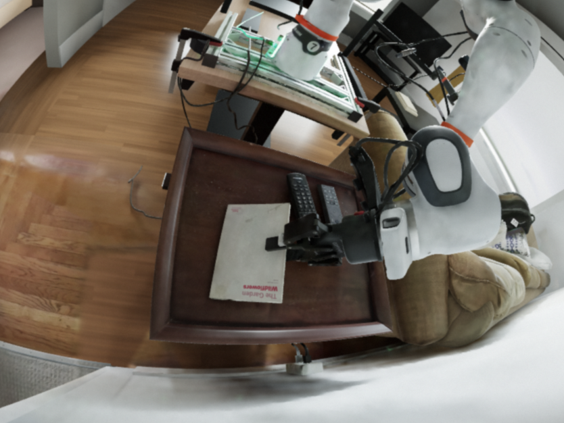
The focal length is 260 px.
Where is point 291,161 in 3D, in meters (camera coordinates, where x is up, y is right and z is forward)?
(0.121, 0.023, 0.623)

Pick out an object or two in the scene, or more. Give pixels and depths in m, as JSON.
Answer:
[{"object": "brown sofa", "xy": [483, 279], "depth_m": 0.560}, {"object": "black remote", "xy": [304, 207], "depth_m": 0.567}, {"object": "outlet box", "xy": [297, 367], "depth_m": 0.716}, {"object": "white book", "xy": [241, 239], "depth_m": 0.459}]

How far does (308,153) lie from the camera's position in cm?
174.0

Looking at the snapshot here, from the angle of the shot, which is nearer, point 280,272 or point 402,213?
point 402,213

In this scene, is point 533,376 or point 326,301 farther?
point 326,301

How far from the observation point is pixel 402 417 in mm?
211

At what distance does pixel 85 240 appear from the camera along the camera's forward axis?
0.877m

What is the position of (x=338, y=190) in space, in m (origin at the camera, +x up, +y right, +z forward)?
(0.056, 0.151, 0.683)

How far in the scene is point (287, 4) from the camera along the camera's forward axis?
1165mm

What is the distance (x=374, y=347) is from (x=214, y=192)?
50.43 inches

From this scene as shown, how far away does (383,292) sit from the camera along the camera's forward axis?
0.559 metres

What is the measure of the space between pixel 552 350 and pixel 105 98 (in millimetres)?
2030

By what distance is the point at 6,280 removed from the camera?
2.004ft

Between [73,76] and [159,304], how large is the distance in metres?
1.791

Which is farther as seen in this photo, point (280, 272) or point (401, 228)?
point (280, 272)

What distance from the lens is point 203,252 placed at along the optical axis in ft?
1.462

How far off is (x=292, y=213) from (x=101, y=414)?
52.9 centimetres

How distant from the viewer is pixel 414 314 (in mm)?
658
